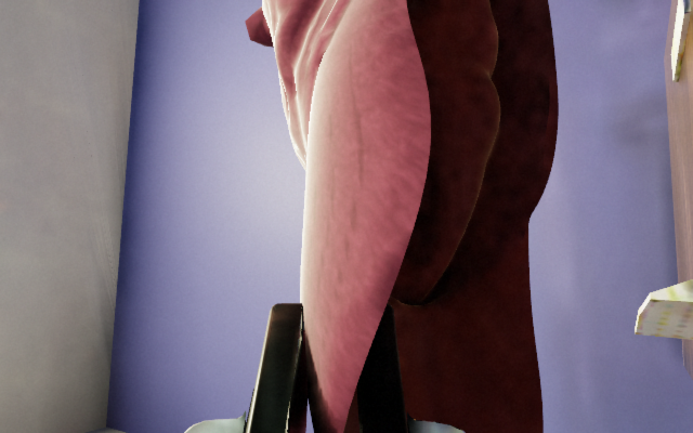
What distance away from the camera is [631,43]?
2.071 feet

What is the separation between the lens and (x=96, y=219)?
107.2 cm

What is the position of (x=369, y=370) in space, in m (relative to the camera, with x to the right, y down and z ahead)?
(0.004, 0.027, 0.086)

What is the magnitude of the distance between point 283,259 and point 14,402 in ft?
1.896

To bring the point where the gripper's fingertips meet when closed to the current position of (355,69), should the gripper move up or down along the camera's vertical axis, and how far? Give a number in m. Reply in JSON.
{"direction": "up", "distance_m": 0.057}

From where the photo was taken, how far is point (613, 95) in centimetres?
63.5

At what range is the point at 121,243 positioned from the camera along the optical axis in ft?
3.659

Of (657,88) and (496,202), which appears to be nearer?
(496,202)

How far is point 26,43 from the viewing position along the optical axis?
96.2 cm

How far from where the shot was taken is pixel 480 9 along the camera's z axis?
0.212 meters

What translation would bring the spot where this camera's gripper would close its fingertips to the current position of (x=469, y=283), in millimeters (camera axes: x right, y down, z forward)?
(56, 3, 105)

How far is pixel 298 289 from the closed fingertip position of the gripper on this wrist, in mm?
756

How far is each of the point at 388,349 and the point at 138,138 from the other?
1170 millimetres

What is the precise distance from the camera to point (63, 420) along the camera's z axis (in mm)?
989

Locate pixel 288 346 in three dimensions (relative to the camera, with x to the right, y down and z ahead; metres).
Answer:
(-0.011, 0.024, 0.090)

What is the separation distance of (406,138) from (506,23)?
0.733 feet

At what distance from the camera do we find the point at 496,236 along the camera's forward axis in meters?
0.228

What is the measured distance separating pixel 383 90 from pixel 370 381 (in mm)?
53

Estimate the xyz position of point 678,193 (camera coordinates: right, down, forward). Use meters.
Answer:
(0.347, -0.024, 0.510)

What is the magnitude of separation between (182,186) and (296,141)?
0.937m

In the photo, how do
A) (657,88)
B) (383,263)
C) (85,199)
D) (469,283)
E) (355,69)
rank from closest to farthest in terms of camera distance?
(383,263) < (355,69) < (469,283) < (657,88) < (85,199)

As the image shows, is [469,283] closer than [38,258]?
Yes

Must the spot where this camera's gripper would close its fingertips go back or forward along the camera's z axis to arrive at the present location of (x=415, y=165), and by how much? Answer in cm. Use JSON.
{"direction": "back", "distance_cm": 2.7}

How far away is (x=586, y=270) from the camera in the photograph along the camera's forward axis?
2.056 ft

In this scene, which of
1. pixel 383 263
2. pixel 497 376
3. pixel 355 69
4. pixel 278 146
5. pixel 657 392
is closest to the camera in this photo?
pixel 383 263

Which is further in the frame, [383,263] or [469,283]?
[469,283]

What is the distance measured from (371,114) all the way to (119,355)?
3.770ft
